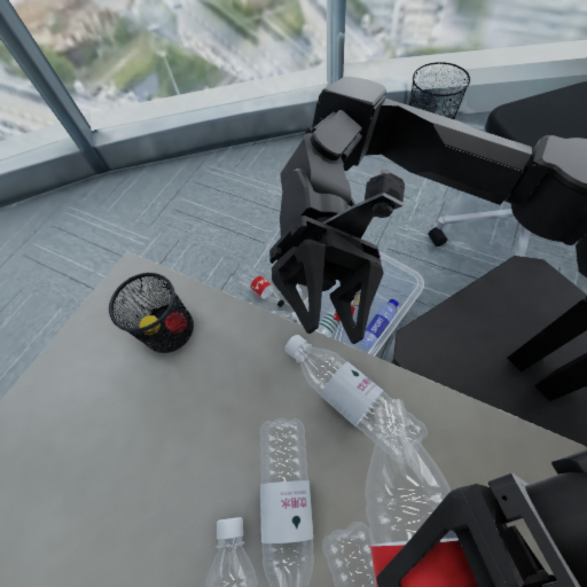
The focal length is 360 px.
### If I'm looking through this camera, how far away is the black mesh pen cup near [161, 313], in inches? Leave out the unit.
23.5

### The surface at [544, 290] is how far from the black mesh pen cup near [161, 313], in inches? Leave out the unit.
43.7

### Now find how far the surface at [163, 480] is from the surface at [242, 463]. I need it in inches. Leave out the unit.
4.2

### Under 33 inches from the camera, the clear water bottle near [282, 549]? Write 1 for yes and 0 for no.
1

### The surface at [315, 274] — depth, in inches? Leave out the unit.
12.6

### Calculate the distance from the surface at [320, 498] to the clear water bottle near [282, 549]. I need it in inches. Leave out the unit.
3.3

